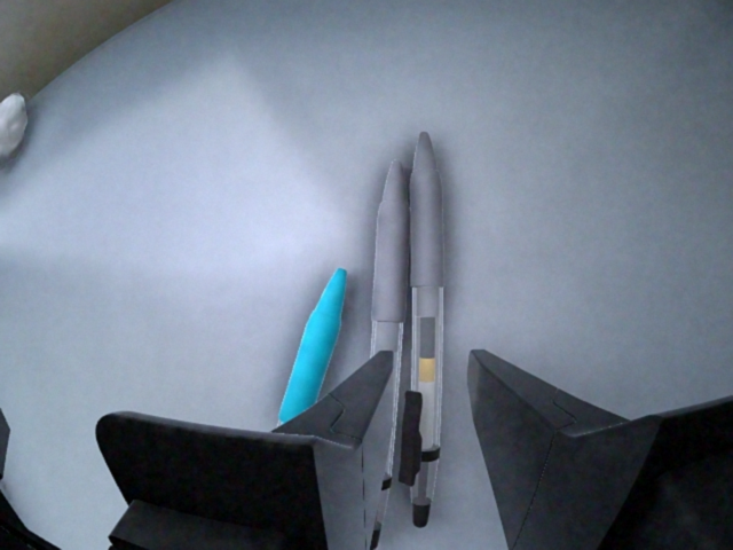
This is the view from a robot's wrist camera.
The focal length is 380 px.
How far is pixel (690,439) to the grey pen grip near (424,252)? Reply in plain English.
Best guess: 10 cm.

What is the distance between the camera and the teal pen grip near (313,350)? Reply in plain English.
About 12 cm from the camera.

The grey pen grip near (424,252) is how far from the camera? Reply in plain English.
12 cm or so.

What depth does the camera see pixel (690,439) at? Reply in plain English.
Close to 3 cm.

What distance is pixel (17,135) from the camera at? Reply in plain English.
Somewhere near 16 cm.

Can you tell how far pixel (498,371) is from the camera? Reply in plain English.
I'd say 8 cm.

